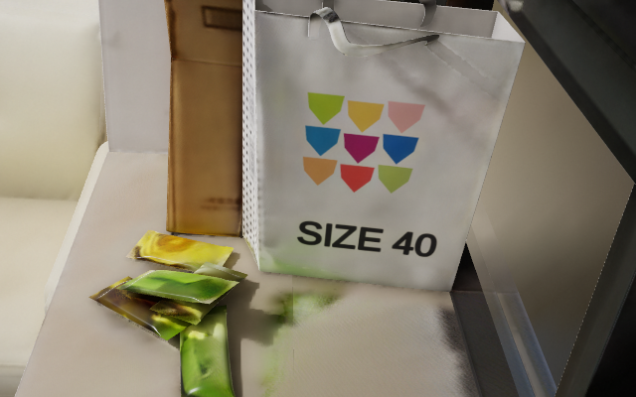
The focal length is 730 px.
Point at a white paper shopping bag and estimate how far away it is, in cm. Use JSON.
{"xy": [391, 134], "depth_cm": 89.7}
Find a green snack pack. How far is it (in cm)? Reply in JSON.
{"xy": [176, 287], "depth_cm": 92.0}
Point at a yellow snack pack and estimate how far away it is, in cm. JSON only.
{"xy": [213, 253], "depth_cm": 106.0}
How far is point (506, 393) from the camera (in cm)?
90.0
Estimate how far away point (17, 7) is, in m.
1.675
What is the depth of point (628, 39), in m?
0.572
